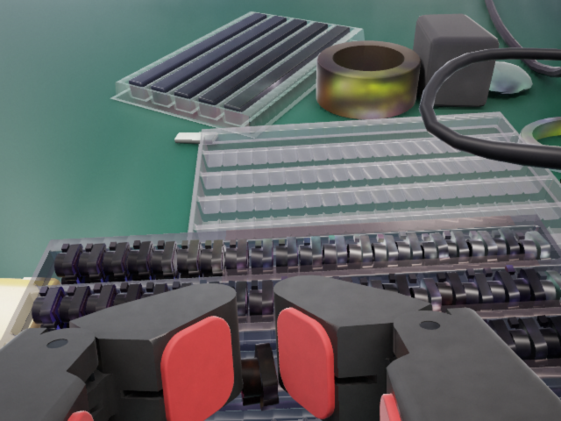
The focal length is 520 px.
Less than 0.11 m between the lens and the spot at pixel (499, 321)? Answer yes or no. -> No.
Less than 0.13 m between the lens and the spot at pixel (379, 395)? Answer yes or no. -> No.
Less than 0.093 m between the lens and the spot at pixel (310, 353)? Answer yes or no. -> No.
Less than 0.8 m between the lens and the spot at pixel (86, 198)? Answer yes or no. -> Yes.
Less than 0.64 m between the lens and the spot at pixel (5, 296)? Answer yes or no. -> Yes.
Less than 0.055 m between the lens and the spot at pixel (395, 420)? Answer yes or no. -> No.
